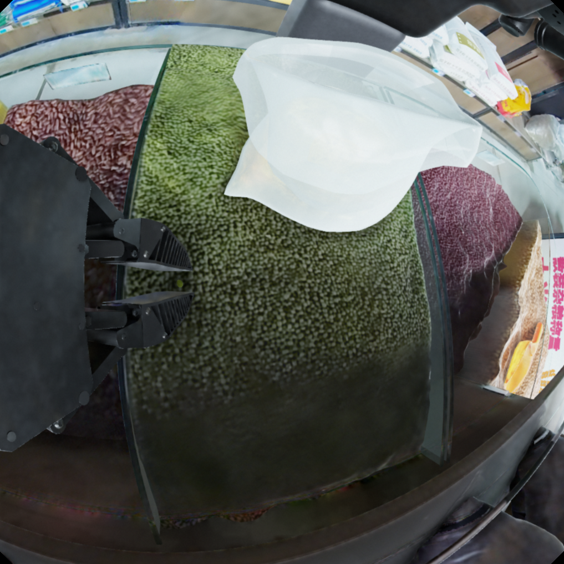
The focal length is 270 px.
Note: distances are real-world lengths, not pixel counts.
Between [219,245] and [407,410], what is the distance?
0.829 ft

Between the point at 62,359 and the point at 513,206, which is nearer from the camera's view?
the point at 62,359

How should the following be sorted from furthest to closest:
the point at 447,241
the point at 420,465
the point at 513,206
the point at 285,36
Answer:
the point at 513,206 > the point at 447,241 > the point at 285,36 > the point at 420,465

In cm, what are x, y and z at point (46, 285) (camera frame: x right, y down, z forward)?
(-6.4, 0.1, 5.4)

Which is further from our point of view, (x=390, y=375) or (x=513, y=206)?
(x=513, y=206)

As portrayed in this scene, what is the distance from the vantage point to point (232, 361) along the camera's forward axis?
0.199m

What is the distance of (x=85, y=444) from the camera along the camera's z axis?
0.250 m

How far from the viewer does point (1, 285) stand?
0.039 meters

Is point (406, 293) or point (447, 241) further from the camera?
point (447, 241)

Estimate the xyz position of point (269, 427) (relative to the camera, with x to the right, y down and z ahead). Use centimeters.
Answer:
(-1.0, 11.9, 19.8)

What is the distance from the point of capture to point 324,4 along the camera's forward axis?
9.11 inches

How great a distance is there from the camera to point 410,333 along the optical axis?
250 millimetres

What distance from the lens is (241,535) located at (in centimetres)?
15.7

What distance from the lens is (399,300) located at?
0.248 m

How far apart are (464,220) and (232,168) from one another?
23.38 inches

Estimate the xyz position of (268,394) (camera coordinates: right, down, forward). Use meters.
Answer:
(-0.011, 0.090, 0.202)

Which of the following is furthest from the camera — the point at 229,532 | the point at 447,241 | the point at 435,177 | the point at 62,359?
the point at 447,241

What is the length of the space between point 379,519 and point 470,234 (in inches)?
25.51

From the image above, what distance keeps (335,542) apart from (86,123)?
1.772ft

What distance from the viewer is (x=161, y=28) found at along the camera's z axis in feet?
2.658

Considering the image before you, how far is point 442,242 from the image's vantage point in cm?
51.9

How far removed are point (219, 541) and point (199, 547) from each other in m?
0.018

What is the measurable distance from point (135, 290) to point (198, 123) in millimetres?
172
